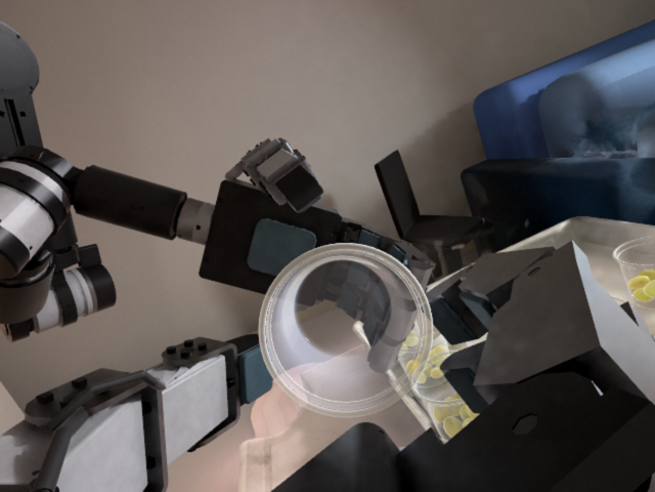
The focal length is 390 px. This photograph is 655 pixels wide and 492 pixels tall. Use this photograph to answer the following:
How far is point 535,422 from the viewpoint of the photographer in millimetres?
52

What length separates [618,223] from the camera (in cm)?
58.3

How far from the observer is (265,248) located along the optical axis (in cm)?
37.8

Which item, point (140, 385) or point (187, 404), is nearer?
point (140, 385)

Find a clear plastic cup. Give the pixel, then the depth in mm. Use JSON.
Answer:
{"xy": [330, 306], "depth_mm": 227}

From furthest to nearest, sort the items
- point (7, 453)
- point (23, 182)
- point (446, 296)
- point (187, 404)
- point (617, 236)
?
1. point (617, 236)
2. point (23, 182)
3. point (446, 296)
4. point (187, 404)
5. point (7, 453)

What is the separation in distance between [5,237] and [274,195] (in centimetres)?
21.6

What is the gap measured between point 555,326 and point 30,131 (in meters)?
0.63

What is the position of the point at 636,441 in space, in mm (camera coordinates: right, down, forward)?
(33, 21, 41)

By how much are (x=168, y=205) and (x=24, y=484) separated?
1.004 feet

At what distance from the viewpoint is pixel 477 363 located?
0.16 meters

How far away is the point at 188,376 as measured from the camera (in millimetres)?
138

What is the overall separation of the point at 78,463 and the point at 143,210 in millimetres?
300

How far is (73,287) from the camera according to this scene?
1.805ft

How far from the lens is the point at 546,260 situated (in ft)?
0.34

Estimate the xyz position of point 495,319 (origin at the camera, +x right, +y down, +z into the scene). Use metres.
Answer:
(0.041, 0.018, 0.093)

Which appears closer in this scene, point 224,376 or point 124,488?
point 124,488

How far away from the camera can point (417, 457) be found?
0.07m
